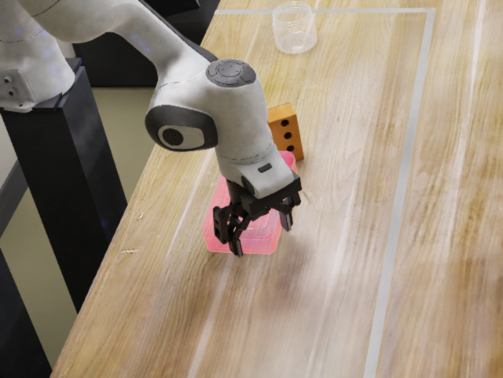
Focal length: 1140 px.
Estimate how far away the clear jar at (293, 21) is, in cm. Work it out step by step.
Physical size: about 10.7 cm
Opposite edges: (290, 2), (298, 53)
Size in the image = sqrt((298 - 290)^2 + (53 - 2)^2) = 52 px
Distance = focal length * physical size / size in the image = 1140 * 10.7 / 52 = 234.6 cm
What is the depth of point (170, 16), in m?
3.646
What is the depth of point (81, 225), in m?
2.478
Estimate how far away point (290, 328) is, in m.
1.709
